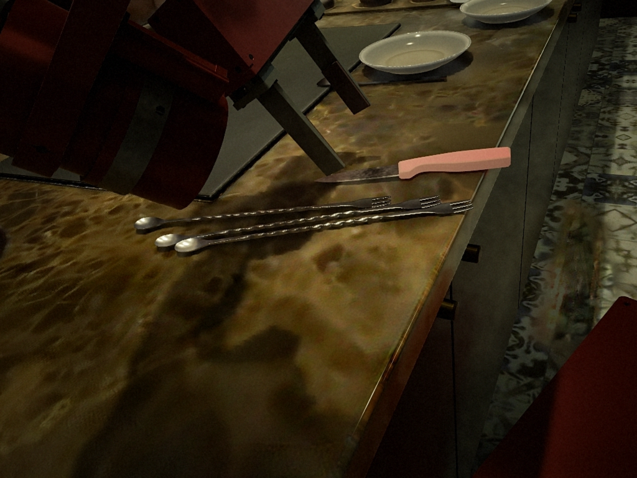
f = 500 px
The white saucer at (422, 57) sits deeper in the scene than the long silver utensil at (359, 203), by 11.3 inches.
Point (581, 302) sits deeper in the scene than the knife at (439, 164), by 34.9 inches.
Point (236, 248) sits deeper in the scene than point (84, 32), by 10.3 inches.
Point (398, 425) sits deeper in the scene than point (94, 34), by 12.1 inches.
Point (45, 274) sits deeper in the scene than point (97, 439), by 6.2 inches.
